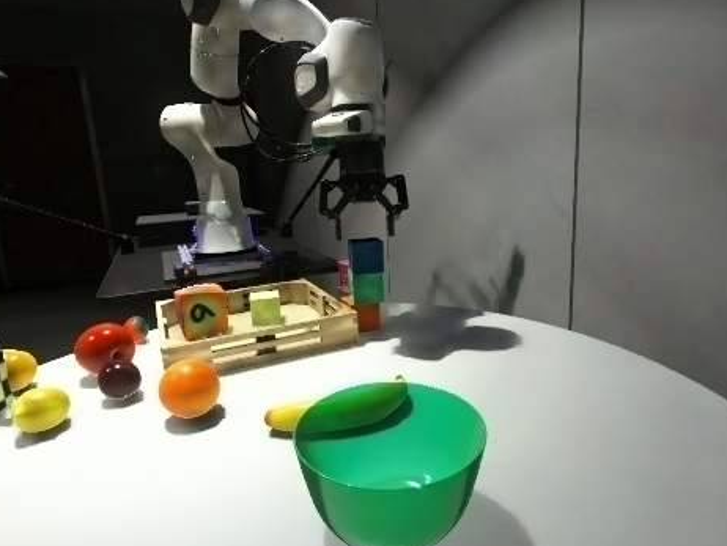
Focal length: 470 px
The camera is separated from the red fruit at 96,356 by six hundred seventy millimetres.
The camera is separated from the blue block at 365,258 by eight hundred two millimetres.
The camera is separated from point 391,104 by two thousand two hundred ninety-five millimetres.
The camera is separated from the orange at 181,391 by five hundred forty-four millimetres.
The camera is separated from the dark plum at 115,384 by six hundred nine millimetres.
The camera is separated from point 246,274 by one thousand two hundred eight millimetres.
Point 202,36 lies at roughly one thousand eighty-two millimetres from the camera.
The distance from the camera to point 324,353 minus the distance to the green bowl at 405,477 comes out to three hundred seventeen millimetres.
